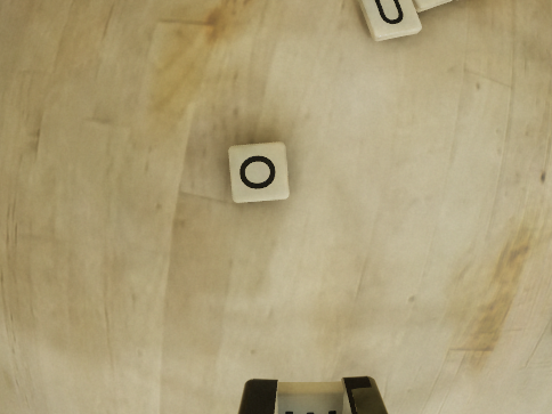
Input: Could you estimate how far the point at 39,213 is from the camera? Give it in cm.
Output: 12.3cm
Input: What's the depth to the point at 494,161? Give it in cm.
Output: 10.9cm
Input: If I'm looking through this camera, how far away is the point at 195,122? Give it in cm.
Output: 11.4cm
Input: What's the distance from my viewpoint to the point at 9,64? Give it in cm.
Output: 11.5cm
